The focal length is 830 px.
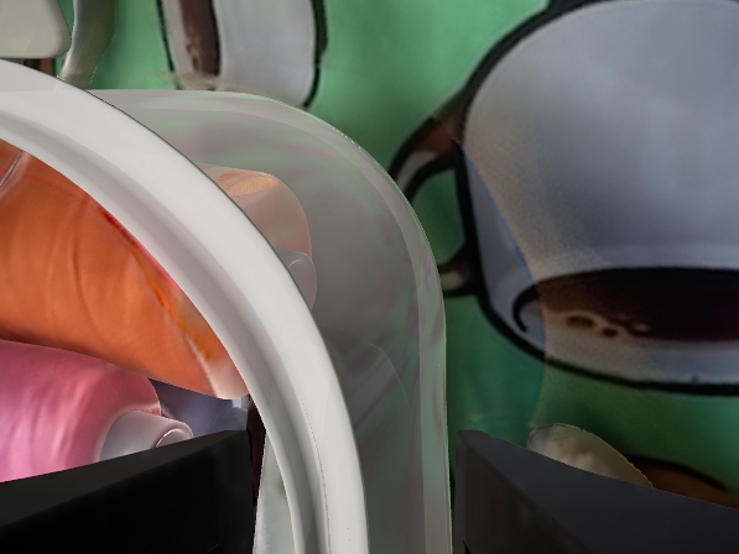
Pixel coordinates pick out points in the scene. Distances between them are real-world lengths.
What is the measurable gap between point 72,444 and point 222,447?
2.9 cm

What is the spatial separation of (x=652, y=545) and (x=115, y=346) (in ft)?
0.251

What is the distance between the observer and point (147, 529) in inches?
2.42

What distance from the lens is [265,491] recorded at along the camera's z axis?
0.373 feet

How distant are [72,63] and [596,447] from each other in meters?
0.120

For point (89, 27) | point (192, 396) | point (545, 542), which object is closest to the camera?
point (545, 542)

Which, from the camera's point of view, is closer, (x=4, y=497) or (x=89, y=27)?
(x=4, y=497)

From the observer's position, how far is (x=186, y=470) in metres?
0.070

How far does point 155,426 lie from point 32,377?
16 millimetres

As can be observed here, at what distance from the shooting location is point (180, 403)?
12.0 centimetres

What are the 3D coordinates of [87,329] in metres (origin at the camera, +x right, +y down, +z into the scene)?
(-0.033, 0.006, 0.100)

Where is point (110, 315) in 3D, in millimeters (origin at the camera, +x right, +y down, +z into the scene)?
(-29, 4, 96)

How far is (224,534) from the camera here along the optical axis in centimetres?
8.3

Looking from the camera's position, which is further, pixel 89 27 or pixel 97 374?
pixel 89 27

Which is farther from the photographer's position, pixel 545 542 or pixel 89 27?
pixel 89 27

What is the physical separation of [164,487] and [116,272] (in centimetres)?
3.6

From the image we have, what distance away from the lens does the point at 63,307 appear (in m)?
0.099

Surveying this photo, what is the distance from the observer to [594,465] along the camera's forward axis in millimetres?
134

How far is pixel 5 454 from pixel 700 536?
0.284 ft

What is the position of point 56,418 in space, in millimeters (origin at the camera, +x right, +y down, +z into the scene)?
(-37, 17, 100)

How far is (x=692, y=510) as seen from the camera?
4.5cm

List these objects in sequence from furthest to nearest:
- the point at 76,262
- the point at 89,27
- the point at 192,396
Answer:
the point at 89,27 > the point at 192,396 > the point at 76,262

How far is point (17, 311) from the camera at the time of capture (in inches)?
4.11
